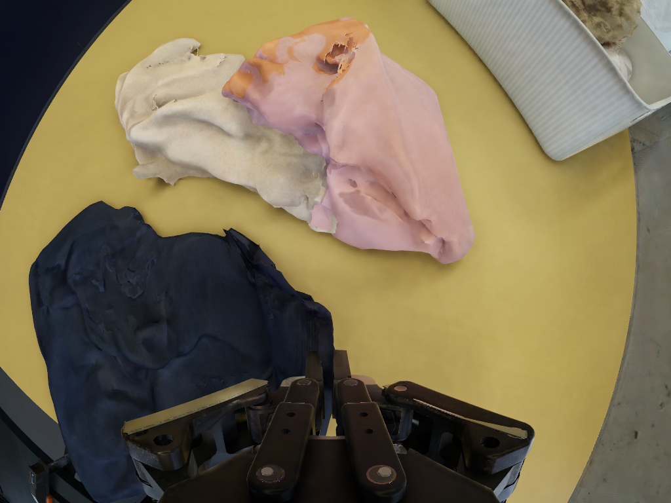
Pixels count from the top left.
Which is nearer to the camera, would you say: the cream white clothing located at (178, 130) or point (446, 12)?
The cream white clothing located at (178, 130).
Say the depth of point (144, 442). Say it as you would aloud.
Sixty-four millimetres.
In this picture, how far from the camera is point (91, 309)? Say it as you would aloud.
Two hundred thirty-seven millimetres.
Measure how much further back point (181, 122) is relative to point (387, 135). Say it as you would aloud.
Sixty-nine millimetres.
What's the depth to point (225, 374)? Say it as you would aloud.
Two hundred forty-two millimetres.
Find the distance between point (440, 128) and the camera. Say it as you would aloud.
Two hundred forty-four millimetres.
what's the real distance point (446, 12) to the cream white clothing located at (178, 130)
Say it as you would aloud.
Three hundred eighty-three millimetres.
Point (440, 128) is how far from point (387, 135)? Say it as you would aloud.
One hundred millimetres.
